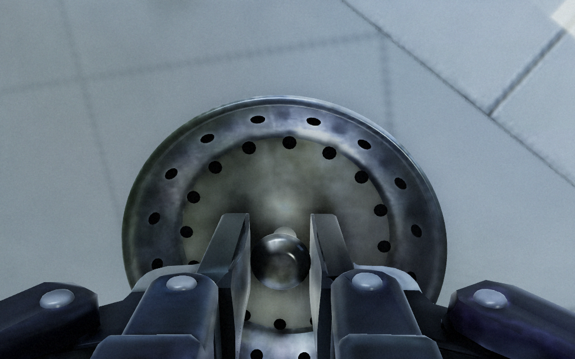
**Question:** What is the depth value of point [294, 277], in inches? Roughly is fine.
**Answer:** 4 inches.

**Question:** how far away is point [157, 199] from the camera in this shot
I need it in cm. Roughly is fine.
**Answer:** 12 centimetres.

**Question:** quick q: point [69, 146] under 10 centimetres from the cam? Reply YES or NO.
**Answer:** NO.

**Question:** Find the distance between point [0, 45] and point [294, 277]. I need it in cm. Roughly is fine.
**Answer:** 15 centimetres.

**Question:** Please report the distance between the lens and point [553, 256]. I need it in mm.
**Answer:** 175 millimetres.

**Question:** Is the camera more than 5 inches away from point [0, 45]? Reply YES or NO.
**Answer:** YES.

